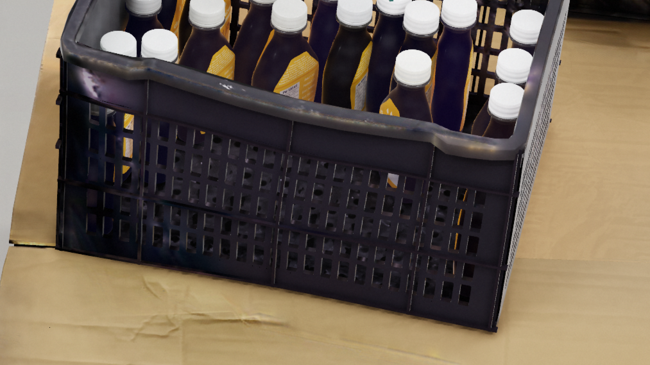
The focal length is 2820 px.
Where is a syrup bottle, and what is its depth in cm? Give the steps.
Pixel: (463, 7)
Opposite edges: (436, 60), (472, 64)
Span in the image = √((472 - 436)² + (64 - 60)²) = 36 px
Actual span ≈ 3.9 cm
Depth = focal length · actual span / span in the image = 2820 · 3.9 / 36 = 305.5 cm
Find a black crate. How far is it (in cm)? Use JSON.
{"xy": [305, 190], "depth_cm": 295.9}
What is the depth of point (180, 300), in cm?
284.0
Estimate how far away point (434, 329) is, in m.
2.837
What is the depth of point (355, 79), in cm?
296.9
